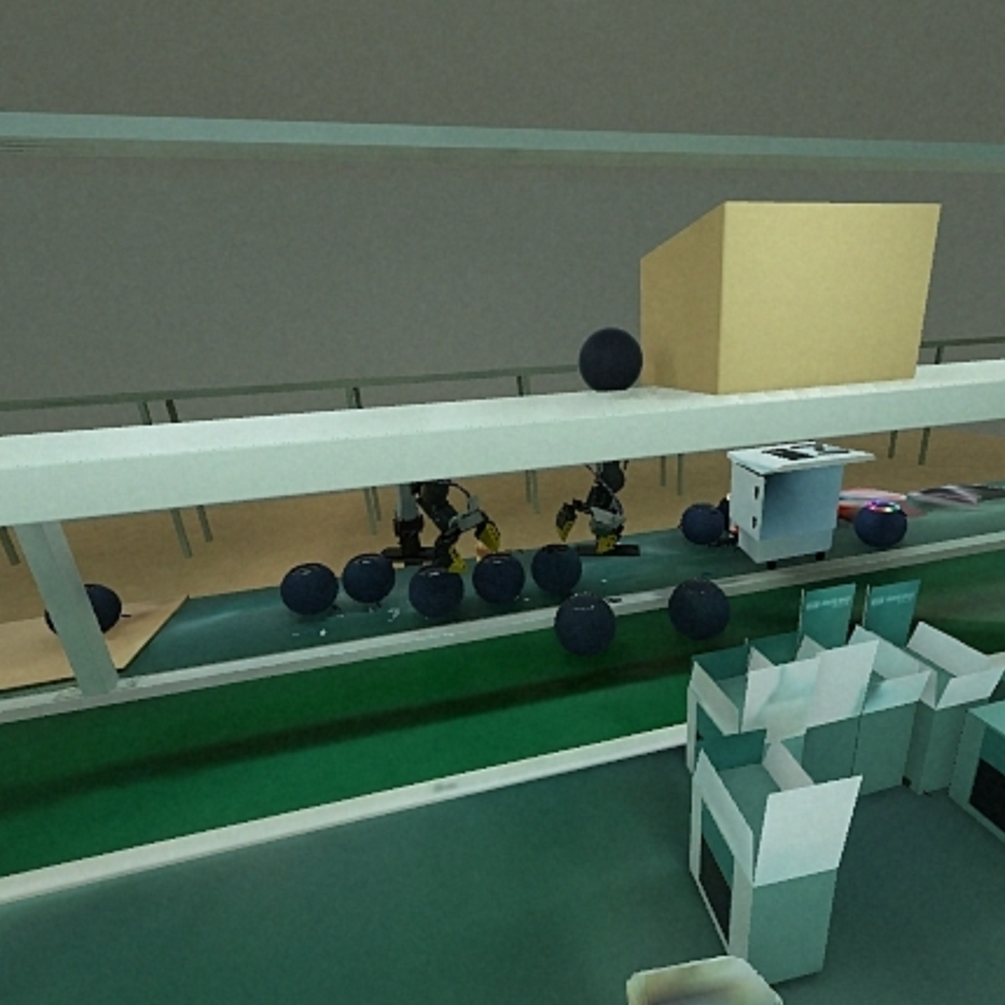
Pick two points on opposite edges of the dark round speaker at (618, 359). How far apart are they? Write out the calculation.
Physical span ≈ 12.2 cm
Endpoints: (577, 359), (642, 359)
Span in pixels = 642 - 577 = 65 px
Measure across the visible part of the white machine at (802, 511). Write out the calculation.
Physical span ≈ 30.2 cm
Endpoints: (801, 444), (804, 553)
Span in pixels = √((804 - 801)² + (553 - 444)²) = 109 px
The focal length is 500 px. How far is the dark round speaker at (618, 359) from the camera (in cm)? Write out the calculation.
Distance from the camera = focal length × physical span / span in pixels = 500 × 12.2 / 65 = 93.8 cm
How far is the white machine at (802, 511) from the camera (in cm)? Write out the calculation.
Distance from the camera = focal length × physical span / span in pixels = 500 × 30.2 / 109 = 138.5 cm
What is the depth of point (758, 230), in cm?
69.6
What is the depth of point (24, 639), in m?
1.175
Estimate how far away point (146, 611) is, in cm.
128.1
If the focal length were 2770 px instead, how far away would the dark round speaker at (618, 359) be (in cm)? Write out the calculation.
Distance from the camera = focal length × physical span / span in pixels = 2770 × 12.2 / 65 = 519.9 cm
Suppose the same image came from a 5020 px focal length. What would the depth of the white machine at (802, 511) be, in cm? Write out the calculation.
Distance from the camera = focal length × physical span / span in pixels = 5020 × 30.2 / 109 = 1390.9 cm
